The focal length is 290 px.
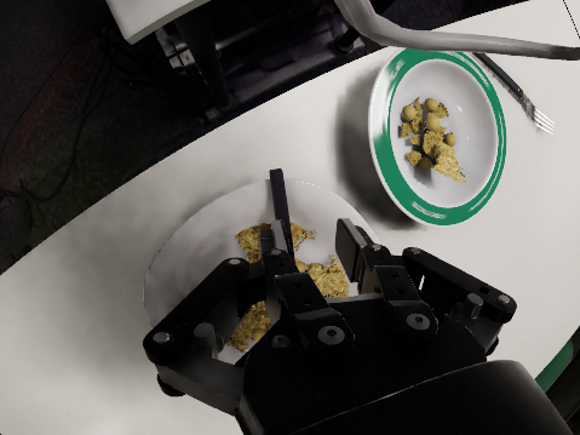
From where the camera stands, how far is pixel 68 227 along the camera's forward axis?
226 mm

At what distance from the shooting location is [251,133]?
0.24m

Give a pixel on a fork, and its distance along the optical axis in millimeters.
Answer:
[483,61], 251 millimeters

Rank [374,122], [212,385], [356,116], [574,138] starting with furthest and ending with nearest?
[574,138] → [356,116] → [374,122] → [212,385]

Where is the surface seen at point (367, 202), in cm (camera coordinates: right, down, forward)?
(7.4, -1.3, 26.6)

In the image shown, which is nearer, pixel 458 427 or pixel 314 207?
pixel 458 427

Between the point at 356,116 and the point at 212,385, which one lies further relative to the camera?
the point at 356,116

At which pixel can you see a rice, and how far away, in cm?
(447, 164), 22.3 cm

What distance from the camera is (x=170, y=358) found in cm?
7.0

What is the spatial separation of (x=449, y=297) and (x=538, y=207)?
371 millimetres

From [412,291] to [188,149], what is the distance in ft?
0.68

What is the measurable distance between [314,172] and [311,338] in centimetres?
19.7

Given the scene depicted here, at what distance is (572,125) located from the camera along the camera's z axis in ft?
1.00

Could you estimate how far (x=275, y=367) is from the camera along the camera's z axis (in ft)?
0.22

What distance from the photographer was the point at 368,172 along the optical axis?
260mm

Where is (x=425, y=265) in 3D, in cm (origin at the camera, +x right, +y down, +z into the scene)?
(5.9, 2.1, 11.4)

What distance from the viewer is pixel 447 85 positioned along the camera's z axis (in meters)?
0.23

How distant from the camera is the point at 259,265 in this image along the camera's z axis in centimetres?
12.4

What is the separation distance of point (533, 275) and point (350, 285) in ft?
1.13
